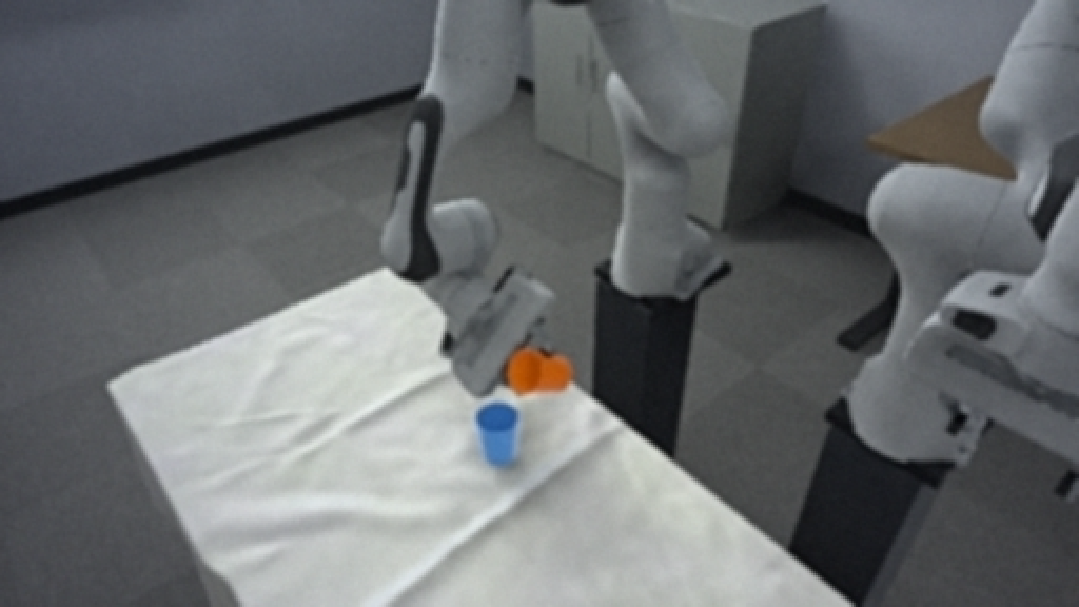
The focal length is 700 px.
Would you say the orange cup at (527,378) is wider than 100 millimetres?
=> no
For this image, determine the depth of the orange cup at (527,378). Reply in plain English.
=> The orange cup at (527,378) sits about 1031 millimetres away.
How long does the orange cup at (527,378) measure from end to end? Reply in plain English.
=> That's around 91 millimetres.
